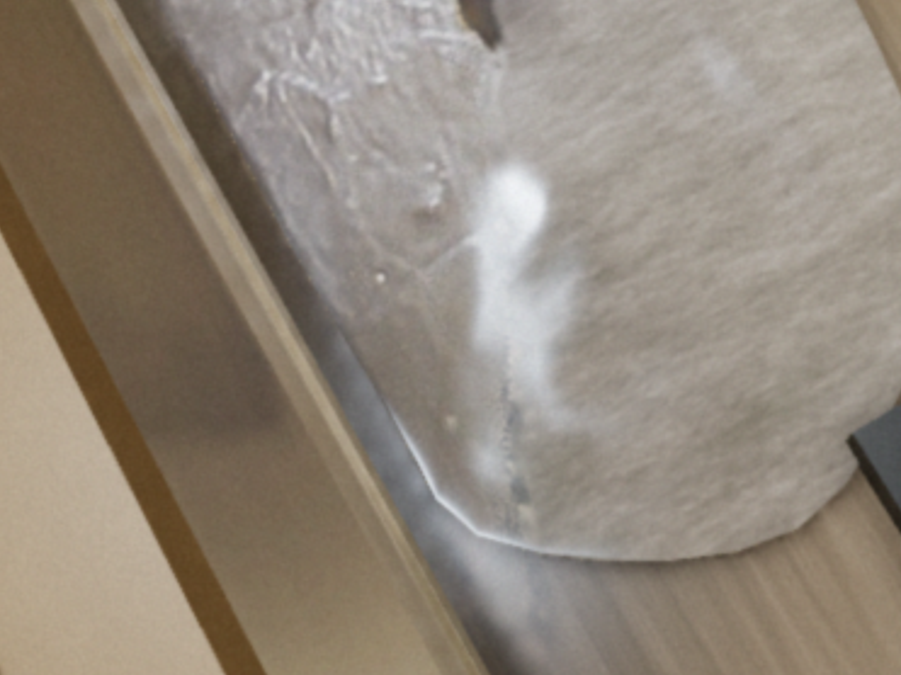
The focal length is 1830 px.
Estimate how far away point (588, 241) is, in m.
0.830
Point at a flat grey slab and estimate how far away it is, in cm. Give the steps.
Pixel: (552, 54)
Opposite edges: (328, 309), (861, 12)
Span in pixels = sqrt((861 - 328)^2 + (309 - 12)^2) = 610 px
Actual span: about 28.7 cm
Depth = focal length * actual span / span in pixels = 1830 * 28.7 / 610 = 86.1 cm
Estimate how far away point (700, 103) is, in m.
0.857
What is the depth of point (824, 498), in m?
0.809
